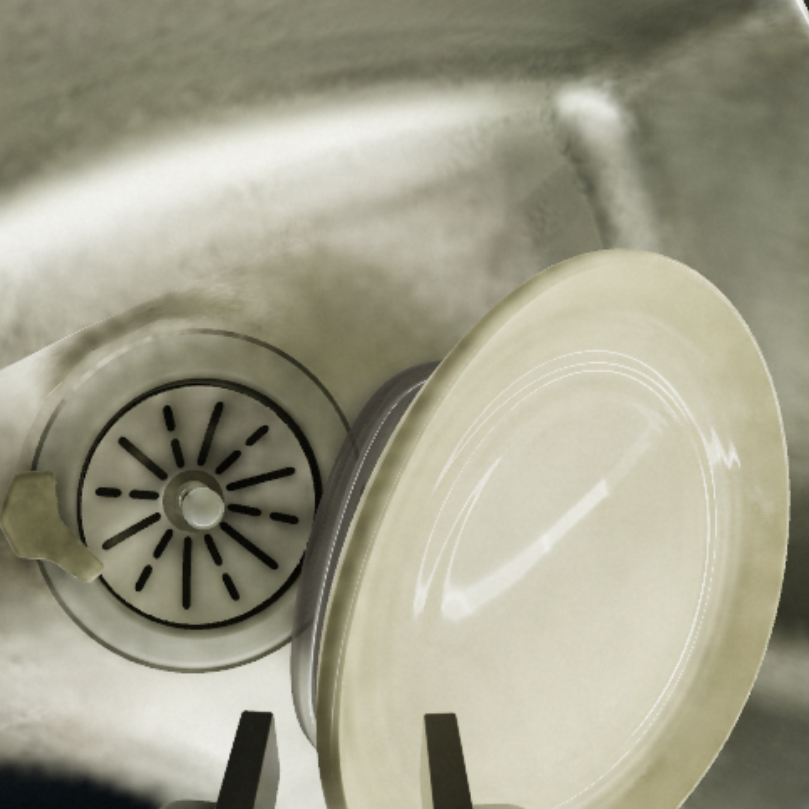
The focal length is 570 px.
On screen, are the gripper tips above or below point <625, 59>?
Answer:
Below
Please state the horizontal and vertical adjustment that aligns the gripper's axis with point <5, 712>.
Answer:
Left 4.5 inches; down 1.1 inches
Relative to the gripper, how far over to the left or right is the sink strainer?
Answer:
Left 2.5 inches
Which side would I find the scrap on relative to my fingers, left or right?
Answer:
Left
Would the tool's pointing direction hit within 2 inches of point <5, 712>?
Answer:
No
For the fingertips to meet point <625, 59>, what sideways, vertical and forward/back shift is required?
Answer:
Right 5.0 inches; up 8.8 inches; forward 5.8 inches
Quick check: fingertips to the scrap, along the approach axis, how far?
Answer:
Roughly 1.6 inches
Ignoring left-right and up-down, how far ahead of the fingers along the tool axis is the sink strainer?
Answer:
Roughly 3.2 inches
